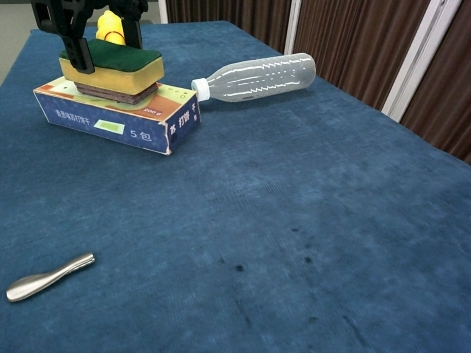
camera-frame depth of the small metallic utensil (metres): 0.208
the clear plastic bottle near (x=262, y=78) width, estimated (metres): 0.062
